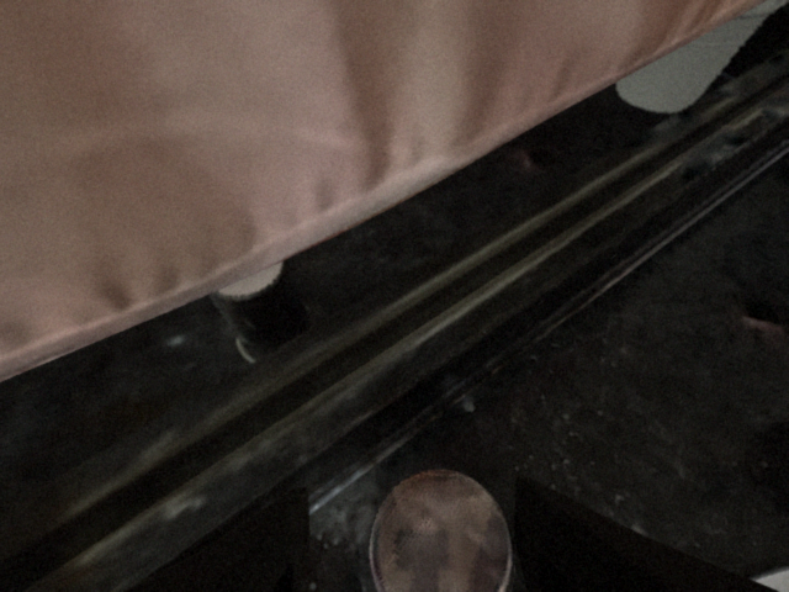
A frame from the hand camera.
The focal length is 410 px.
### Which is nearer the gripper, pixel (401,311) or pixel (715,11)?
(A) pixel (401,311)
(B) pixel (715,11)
(A)

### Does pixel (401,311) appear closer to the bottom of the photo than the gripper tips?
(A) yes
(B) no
(B)

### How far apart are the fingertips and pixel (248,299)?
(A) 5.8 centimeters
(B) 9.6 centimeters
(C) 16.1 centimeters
(A)

